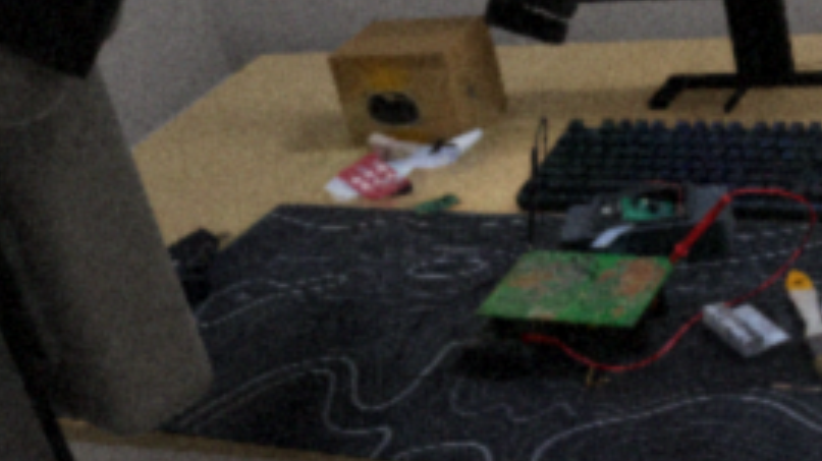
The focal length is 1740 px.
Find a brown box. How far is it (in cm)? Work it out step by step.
Position in the image: (435, 96)
Opposite edges: (339, 102), (497, 63)
Size in the image = √((497 − 339)² + (102 − 63)²) = 163 px
True size ≈ 18.4 cm
Depth = focal length × true size ÷ size in the image = 1740 × 18.4 ÷ 163 = 196.4 cm
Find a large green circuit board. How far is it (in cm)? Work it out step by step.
Position in the image: (603, 288)
Opposite edges: (486, 301), (668, 311)
Size in the image = √((668 − 486)² + (311 − 301)²) = 182 px
True size ≈ 15.6 cm
Depth = focal length × true size ÷ size in the image = 1740 × 15.6 ÷ 182 = 149.1 cm
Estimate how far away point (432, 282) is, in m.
1.651
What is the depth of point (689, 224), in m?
1.552
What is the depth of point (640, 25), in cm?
274.2
